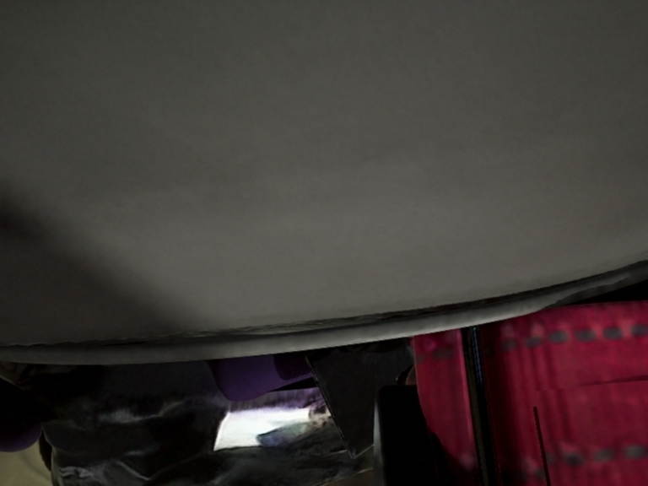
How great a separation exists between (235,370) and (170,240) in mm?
142

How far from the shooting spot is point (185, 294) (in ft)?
0.224

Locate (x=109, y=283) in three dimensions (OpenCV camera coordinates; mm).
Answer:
(-25, 5, 67)

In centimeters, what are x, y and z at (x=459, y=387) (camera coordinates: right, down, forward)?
(1.9, 2.0, 7.8)

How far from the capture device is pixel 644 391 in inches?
2.69

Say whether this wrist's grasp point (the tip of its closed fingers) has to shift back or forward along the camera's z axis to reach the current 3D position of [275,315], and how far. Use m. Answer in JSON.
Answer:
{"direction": "back", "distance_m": 0.020}

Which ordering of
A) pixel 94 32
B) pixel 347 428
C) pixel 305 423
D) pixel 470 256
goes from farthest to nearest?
pixel 305 423 > pixel 347 428 > pixel 470 256 > pixel 94 32

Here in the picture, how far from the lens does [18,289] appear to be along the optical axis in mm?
69

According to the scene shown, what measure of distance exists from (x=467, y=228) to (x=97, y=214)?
0.133 feet

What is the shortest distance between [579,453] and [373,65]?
0.052 meters

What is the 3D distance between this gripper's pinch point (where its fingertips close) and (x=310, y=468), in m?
0.153

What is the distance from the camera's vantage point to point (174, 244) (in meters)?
0.062

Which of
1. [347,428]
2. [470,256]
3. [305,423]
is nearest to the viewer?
[470,256]

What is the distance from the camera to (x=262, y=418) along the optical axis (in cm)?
20.2

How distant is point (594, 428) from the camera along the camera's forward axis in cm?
6.8

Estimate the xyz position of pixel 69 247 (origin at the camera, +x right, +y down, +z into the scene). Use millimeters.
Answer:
(-28, 1, 63)

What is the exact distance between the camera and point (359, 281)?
0.069 metres

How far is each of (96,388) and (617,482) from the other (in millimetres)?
169

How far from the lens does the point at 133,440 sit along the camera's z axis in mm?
197

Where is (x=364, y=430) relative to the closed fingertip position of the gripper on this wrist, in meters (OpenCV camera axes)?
(-0.009, 0.027, 0.077)

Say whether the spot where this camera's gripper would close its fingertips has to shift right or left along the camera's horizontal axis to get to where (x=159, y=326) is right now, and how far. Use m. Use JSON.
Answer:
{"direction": "left", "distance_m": 0.042}

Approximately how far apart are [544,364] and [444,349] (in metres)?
0.013

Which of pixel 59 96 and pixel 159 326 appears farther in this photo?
pixel 159 326

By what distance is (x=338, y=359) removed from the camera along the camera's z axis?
6.78 inches

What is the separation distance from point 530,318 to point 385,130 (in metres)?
0.038

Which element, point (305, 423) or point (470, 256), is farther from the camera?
point (305, 423)

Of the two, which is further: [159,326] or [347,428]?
[347,428]
